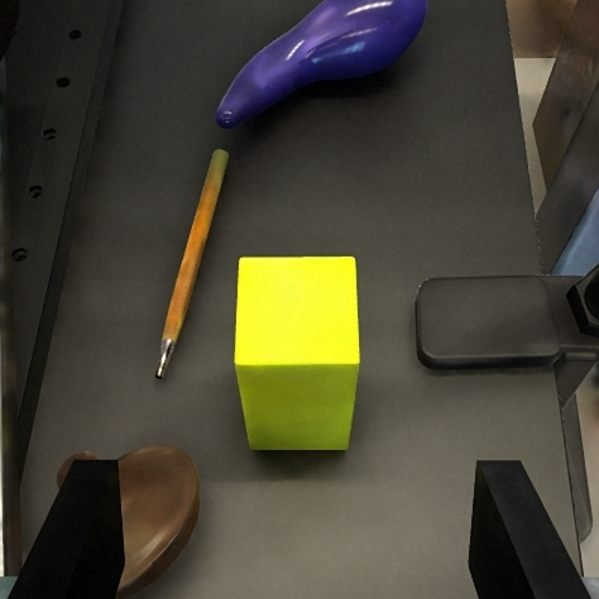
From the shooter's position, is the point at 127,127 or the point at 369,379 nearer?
the point at 369,379

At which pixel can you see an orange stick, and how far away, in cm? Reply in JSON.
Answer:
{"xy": [163, 359], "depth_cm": 24.9}

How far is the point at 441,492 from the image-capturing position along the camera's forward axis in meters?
0.233

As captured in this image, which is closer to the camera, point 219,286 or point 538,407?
point 538,407

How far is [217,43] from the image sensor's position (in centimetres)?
32.3

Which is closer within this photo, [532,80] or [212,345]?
[212,345]

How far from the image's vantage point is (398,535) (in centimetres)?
22.7

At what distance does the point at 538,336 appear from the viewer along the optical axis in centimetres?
24.7

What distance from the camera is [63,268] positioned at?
26.8 cm

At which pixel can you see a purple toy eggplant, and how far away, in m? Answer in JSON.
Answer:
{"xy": [384, 23], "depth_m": 0.287}

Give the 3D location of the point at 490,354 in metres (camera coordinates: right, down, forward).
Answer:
(0.058, 0.016, 0.245)

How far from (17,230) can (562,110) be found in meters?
0.959

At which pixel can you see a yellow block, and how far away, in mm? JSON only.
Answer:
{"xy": [315, 372], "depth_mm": 190}

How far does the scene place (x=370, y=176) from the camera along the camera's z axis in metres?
0.289

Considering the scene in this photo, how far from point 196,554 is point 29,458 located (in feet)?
0.189

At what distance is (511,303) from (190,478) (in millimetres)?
113

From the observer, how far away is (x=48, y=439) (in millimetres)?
242

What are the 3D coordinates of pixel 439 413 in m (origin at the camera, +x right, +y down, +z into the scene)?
(0.042, 0.034, 0.245)

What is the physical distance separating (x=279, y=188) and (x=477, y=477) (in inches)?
6.75

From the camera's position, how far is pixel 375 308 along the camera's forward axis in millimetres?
262
